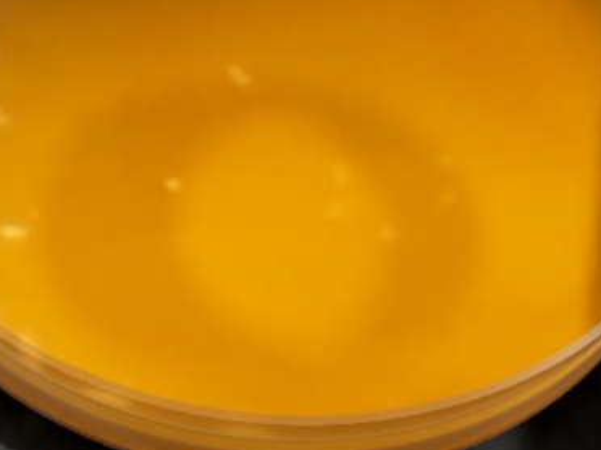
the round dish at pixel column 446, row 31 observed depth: 310 mm
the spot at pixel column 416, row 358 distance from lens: 276 mm
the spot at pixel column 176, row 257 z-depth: 283 mm
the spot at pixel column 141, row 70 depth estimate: 301 mm
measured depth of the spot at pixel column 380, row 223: 289 mm
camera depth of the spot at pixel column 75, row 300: 277 mm
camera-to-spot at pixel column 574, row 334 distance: 280 mm
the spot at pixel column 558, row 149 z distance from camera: 299 mm
